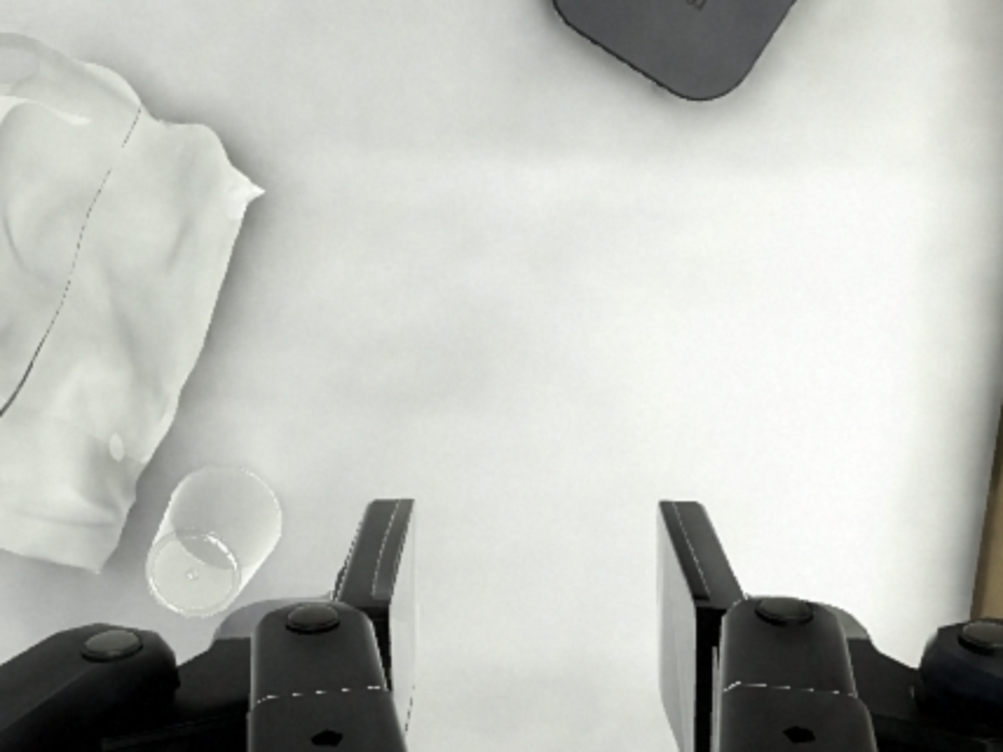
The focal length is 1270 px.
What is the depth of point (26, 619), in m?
0.32
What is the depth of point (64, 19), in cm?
27.7
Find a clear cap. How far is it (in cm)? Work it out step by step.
Pixel: (207, 535)
Edge pixels: (164, 517), (259, 565)
Apparent size = √((259 - 164)² + (565 - 517)²) = 106 px
Physical size ≈ 2.4 cm
Distance from the camera = focal length × physical size / apparent size = 1270 × 2.4 / 106 = 28.8 cm
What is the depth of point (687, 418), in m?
0.30
